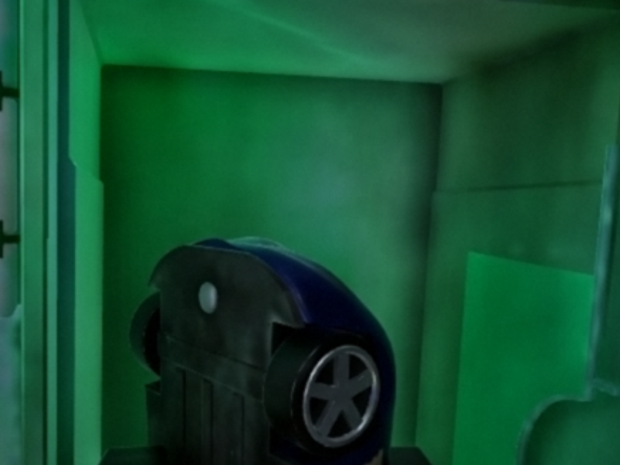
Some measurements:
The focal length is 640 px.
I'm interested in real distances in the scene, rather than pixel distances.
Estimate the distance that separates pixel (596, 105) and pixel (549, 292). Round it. Around 1 in.
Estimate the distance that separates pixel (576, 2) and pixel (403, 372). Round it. Around 3 in.
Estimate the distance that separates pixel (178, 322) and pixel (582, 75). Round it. Around 3 in.
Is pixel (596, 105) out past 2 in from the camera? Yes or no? yes
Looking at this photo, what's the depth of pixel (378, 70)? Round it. Roughly 5 in.
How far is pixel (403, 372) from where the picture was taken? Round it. That's 5 in.
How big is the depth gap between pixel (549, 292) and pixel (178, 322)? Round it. Depth difference is 1 in.
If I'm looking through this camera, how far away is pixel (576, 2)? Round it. It's roughly 3 in from the lens.
